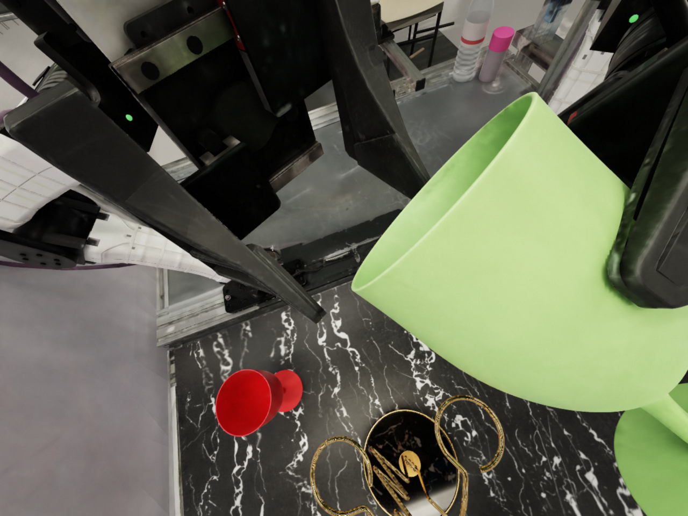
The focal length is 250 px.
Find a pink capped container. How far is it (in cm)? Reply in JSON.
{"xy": [502, 34], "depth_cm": 66.1}
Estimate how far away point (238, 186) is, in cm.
14.1
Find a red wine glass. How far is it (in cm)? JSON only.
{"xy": [236, 407], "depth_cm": 39.7}
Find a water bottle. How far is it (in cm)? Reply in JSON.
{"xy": [484, 8], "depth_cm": 61.5}
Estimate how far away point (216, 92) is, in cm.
12.5
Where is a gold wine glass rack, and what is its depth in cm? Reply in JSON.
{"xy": [419, 481], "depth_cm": 40.6}
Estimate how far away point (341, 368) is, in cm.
50.7
